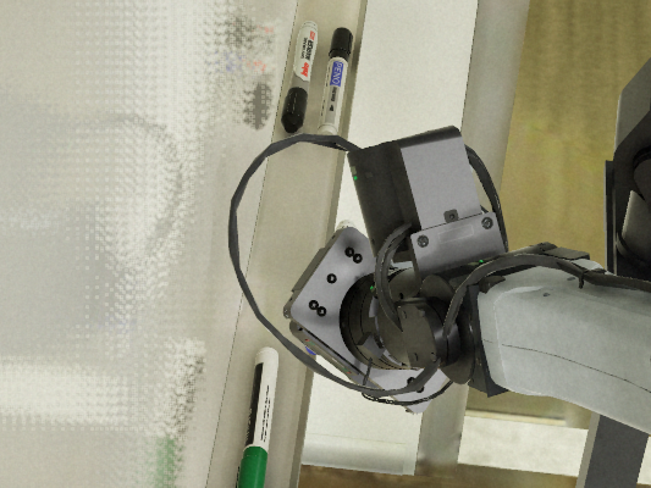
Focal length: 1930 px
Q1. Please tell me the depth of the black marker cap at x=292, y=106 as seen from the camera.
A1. approx. 1.52m

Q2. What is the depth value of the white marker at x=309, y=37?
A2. approx. 1.59m

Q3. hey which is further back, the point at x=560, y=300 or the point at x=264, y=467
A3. the point at x=264, y=467

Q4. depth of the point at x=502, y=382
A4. approx. 0.92m

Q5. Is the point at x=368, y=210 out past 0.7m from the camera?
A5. yep

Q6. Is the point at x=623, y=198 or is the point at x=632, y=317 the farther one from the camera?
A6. the point at x=623, y=198

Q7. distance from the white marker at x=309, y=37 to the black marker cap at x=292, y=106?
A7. approx. 0.10m

